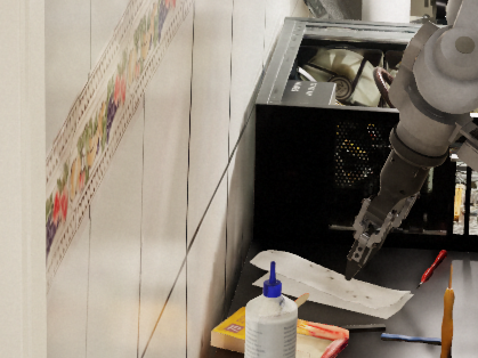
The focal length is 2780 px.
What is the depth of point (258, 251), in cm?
362.0
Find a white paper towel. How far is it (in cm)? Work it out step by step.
Location: (323, 287)
Edges: (251, 262), (401, 306)
Span in the image = sqrt((401 - 251)^2 + (306 - 262)^2) = 156 px
True span: about 19.7 cm
Distance = focal length * true span / span in the image = 2780 * 19.7 / 156 = 351.1 cm
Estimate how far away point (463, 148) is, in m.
3.093
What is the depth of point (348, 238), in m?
3.643
